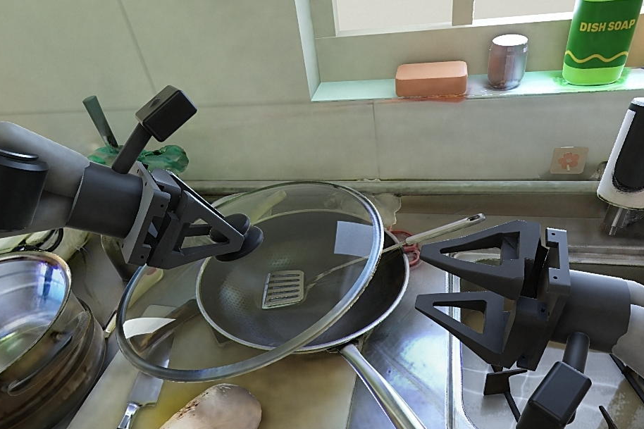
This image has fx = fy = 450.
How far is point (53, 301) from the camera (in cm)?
80.7
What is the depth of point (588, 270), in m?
0.781
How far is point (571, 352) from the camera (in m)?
0.308
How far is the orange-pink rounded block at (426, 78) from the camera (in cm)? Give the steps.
Actual size ≈ 11.7 cm
Endpoints: (395, 80), (467, 77)
Size in pixels = sqrt((467 - 395)^2 + (80 - 77)^2) = 72 px
Depth = focal length * actual size / size in pixels = 450 * 11.7 / 72 = 73.1 cm
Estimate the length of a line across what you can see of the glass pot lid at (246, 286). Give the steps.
Actual size ≈ 27.4 cm
Endpoints: (141, 371), (362, 194)
Size in pixels = sqrt((362 - 141)^2 + (371 - 194)^2) = 283 px
